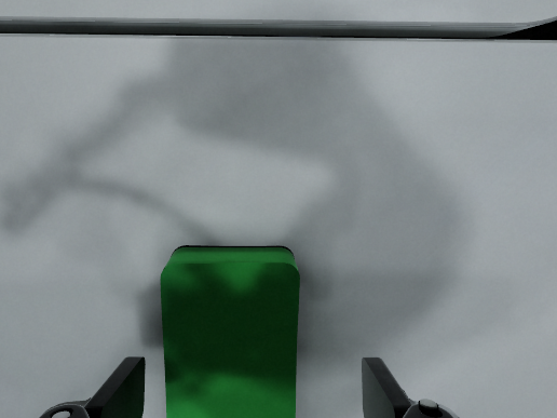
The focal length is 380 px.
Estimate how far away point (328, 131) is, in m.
0.16
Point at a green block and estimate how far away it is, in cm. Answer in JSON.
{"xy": [233, 323], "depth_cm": 15.2}
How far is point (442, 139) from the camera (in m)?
0.16
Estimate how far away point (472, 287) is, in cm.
17.4
